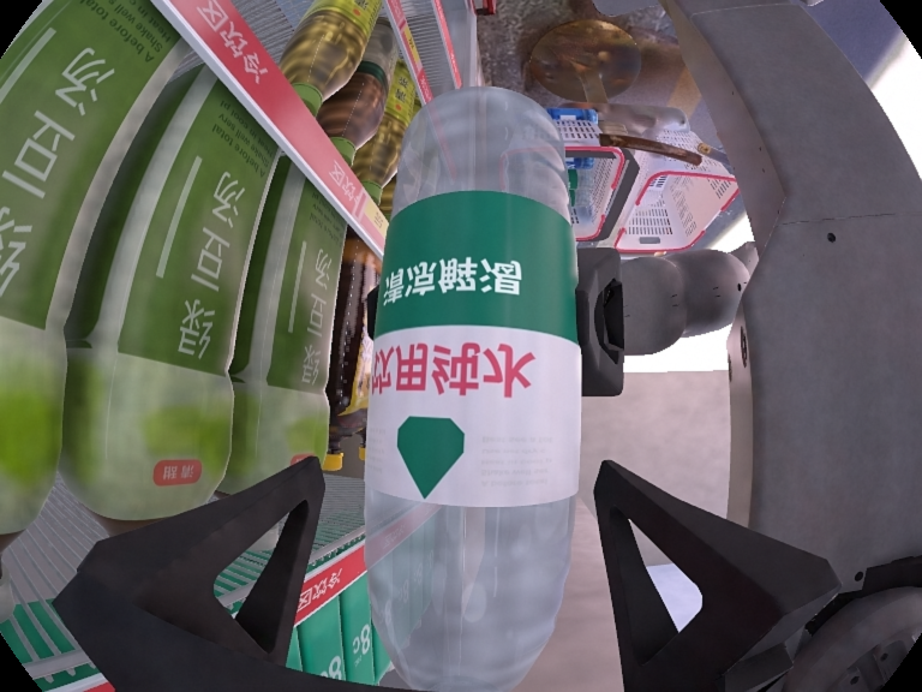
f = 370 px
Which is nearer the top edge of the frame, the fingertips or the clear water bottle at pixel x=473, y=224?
the clear water bottle at pixel x=473, y=224
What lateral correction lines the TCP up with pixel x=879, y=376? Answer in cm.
28.2 cm right
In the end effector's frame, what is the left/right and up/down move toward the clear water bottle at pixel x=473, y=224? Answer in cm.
0.4 cm right; 7.4 cm up
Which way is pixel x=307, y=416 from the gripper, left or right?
left
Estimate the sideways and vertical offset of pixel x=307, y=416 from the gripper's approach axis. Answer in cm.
8.8 cm left; 3.3 cm down
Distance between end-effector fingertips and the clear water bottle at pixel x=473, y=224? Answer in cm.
7.5 cm
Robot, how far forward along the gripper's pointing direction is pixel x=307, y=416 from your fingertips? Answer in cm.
7.9 cm
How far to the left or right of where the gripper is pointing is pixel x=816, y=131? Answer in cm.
29.5 cm right
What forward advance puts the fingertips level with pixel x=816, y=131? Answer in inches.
5.8 in
